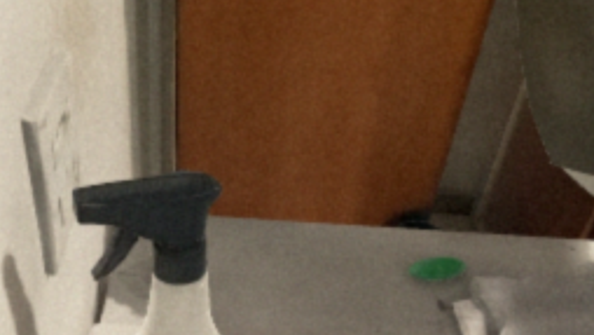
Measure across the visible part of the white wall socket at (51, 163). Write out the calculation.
Real size ≈ 12.2 cm
Edge pixels: (45, 70), (59, 266)
Apparent size = √((59 − 45)² + (266 − 70)²) = 196 px
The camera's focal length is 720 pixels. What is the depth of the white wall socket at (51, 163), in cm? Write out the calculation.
Depth = focal length × real size / apparent size = 720 × 12.2 / 196 = 44.8 cm
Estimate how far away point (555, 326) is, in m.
0.604
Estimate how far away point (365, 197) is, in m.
1.915
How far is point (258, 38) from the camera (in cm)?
155.3
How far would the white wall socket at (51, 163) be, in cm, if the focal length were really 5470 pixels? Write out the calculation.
Depth = focal length × real size / apparent size = 5470 × 12.2 / 196 = 340.5 cm
